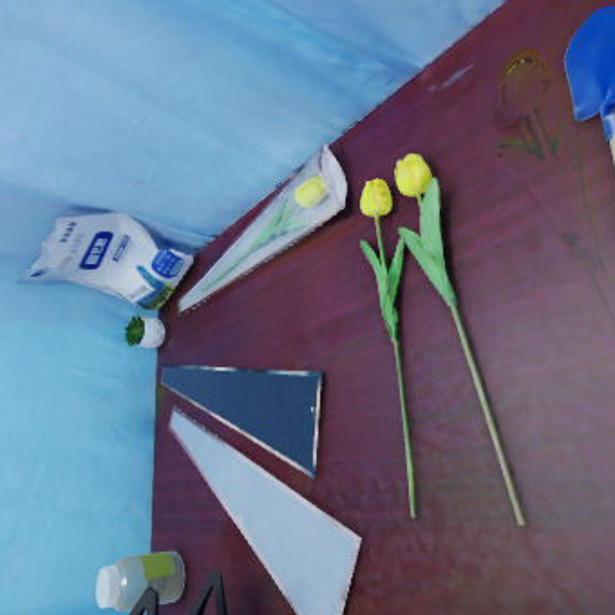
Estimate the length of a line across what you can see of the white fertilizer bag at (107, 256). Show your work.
Actual size: about 25.7 cm
Opposite edges: (43, 243), (185, 272)
Size in the image = sqrt((185 - 43)^2 + (272 - 243)^2) = 145 px
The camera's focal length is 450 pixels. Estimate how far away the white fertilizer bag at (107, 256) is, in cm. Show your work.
Distance = focal length * actual size / size in the image = 450 * 25.7 / 145 = 79.8 cm
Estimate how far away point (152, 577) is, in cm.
63.1
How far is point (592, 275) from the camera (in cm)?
33.6
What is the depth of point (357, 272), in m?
0.526
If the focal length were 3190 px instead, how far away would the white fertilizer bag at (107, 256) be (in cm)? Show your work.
Distance = focal length * actual size / size in the image = 3190 * 25.7 / 145 = 565.4 cm
